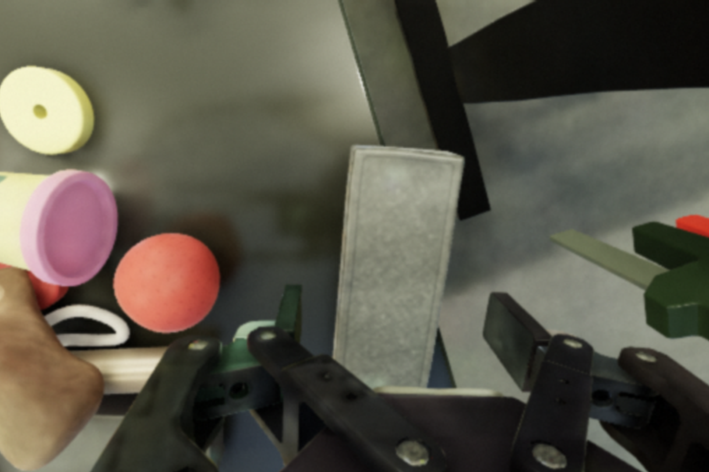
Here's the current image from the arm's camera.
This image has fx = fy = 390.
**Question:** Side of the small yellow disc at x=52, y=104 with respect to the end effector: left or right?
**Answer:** left

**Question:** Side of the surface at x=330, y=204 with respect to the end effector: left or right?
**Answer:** left

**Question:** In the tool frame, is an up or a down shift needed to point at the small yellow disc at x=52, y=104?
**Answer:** You'd move up.

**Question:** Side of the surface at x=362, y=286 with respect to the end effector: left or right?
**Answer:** left

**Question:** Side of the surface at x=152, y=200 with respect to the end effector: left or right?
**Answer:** left

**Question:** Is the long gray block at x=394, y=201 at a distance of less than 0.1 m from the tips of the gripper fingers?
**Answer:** Yes.

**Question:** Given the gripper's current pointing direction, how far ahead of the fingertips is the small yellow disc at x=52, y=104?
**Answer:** 3 cm in the pointing direction.

